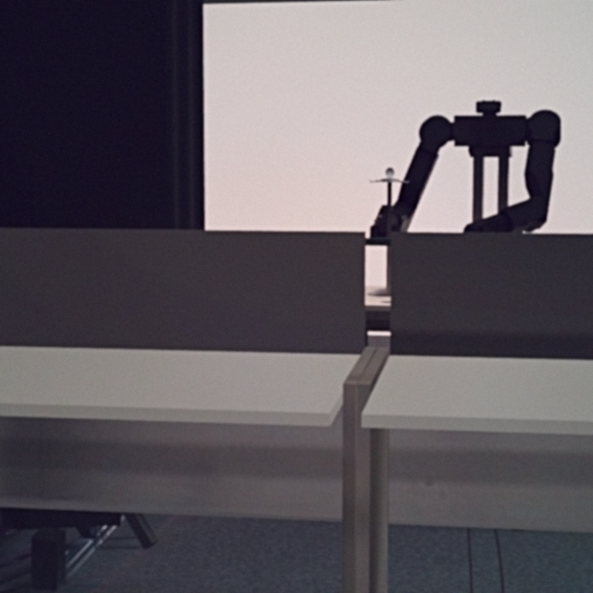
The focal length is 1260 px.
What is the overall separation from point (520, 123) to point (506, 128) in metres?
0.053

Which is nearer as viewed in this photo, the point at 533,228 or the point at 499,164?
the point at 533,228

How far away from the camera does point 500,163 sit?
4743mm

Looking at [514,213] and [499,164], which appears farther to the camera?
[499,164]

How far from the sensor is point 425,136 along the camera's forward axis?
15.284 feet

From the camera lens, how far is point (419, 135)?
466.3cm

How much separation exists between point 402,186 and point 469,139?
1.026ft

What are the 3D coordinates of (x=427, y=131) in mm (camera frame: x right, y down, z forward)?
(485, -611, 4654)

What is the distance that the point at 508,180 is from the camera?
4751 mm

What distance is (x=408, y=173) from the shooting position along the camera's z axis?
473.0 cm

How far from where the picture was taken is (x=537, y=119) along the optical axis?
4582mm

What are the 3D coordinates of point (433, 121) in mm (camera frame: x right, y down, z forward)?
(506, -646, 4640)

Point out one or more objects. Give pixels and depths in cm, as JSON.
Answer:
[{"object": "pole stand", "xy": [388, 171], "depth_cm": 429.8}]

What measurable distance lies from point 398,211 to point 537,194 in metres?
0.541

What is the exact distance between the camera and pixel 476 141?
4.626 m

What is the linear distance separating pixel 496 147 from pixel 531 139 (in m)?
0.138

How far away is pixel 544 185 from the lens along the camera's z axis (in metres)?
4.471
